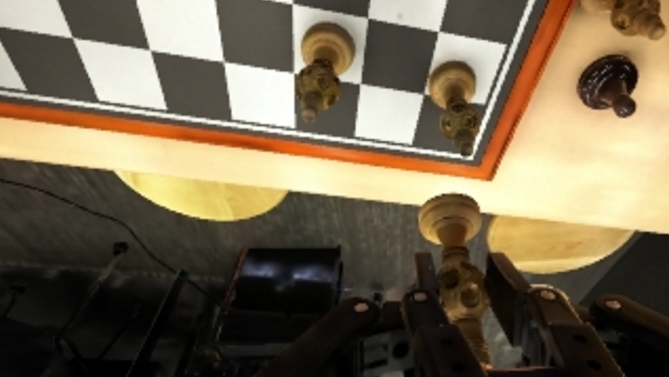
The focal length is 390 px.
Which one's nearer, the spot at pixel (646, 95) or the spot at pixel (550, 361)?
the spot at pixel (550, 361)
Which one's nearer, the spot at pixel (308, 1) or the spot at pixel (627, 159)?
the spot at pixel (308, 1)
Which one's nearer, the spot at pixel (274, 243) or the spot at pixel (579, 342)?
the spot at pixel (579, 342)
